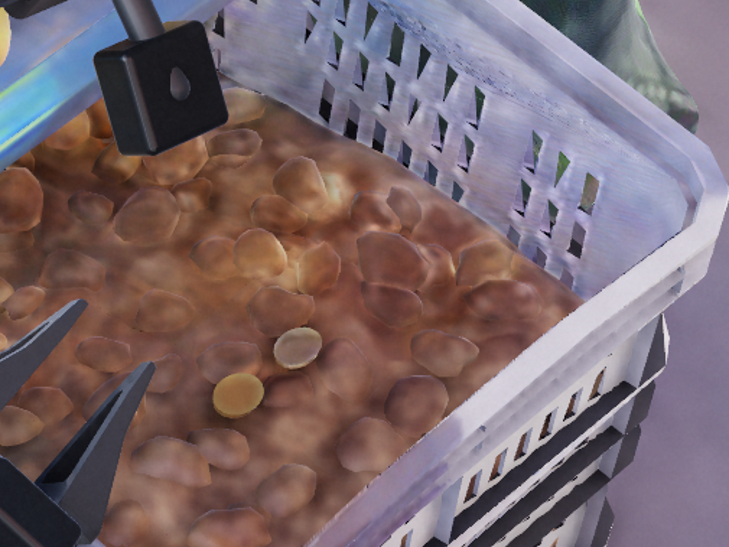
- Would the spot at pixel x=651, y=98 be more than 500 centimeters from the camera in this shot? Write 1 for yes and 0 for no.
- 0
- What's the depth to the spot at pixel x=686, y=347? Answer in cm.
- 230 centimeters.
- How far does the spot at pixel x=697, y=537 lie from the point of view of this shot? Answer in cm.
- 223 centimeters.
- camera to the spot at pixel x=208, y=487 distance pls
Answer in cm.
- 203 centimeters.
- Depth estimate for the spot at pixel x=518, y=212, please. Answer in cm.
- 212 centimeters.
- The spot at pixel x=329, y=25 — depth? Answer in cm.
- 214 centimeters.
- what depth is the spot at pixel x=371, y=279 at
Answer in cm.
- 210 centimeters.
